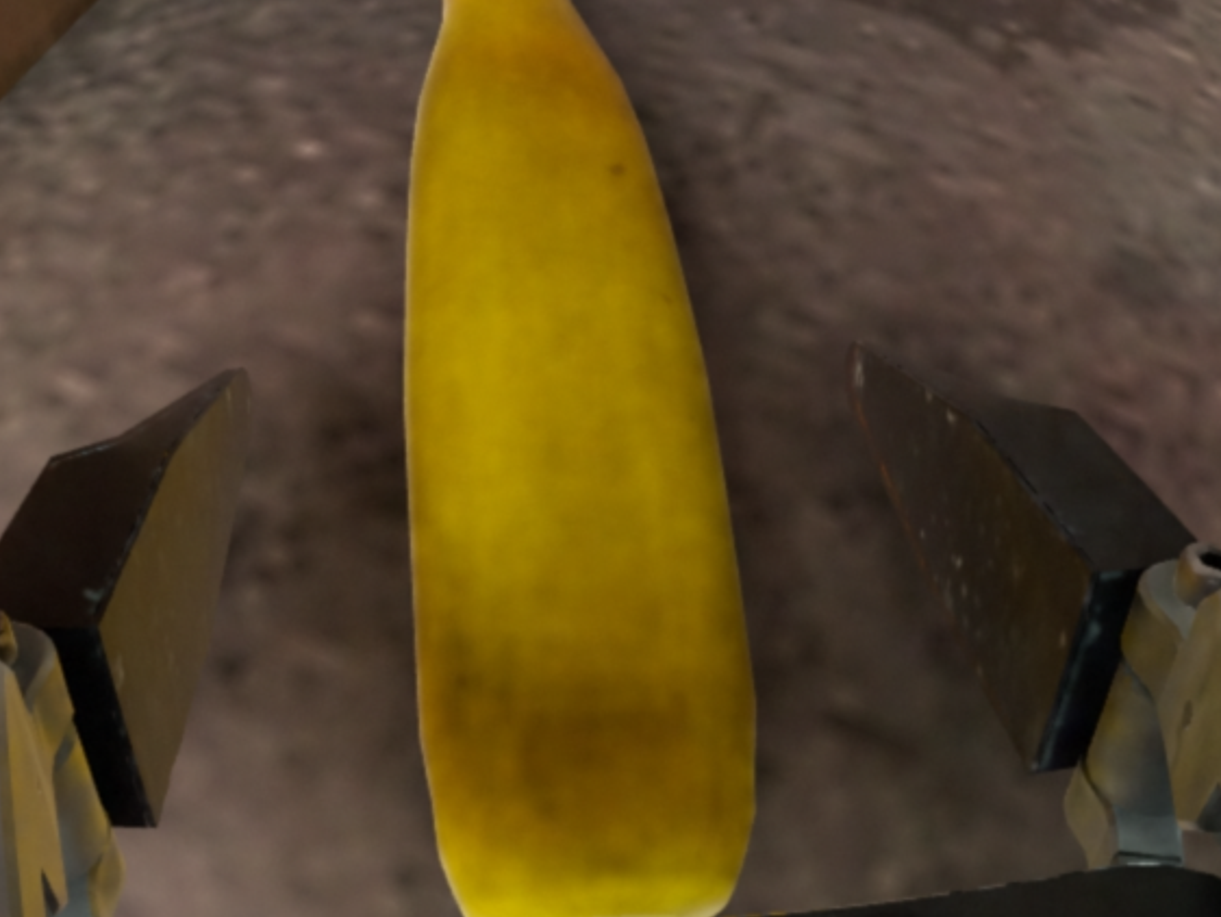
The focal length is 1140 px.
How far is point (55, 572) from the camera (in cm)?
8.2
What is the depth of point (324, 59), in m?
0.19
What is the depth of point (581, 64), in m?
0.14
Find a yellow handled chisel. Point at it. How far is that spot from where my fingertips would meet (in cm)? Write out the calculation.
Where the fingertips would meet: pixel (551, 363), depth ≈ 13.5 cm
Yellow handled chisel: pixel (518, 183), depth ≈ 12.4 cm
Ahead = object depth − fingertip depth = 12.4 − 13.5 = -1.1 cm
Right of the fingertips ≈ -0.5 cm
Down from the fingertips ≈ -1.9 cm
Total distance = √(ahead² + right² + down²) = √((-1.1)² + (-0.5)² + (-1.9)²) = 2.3 cm
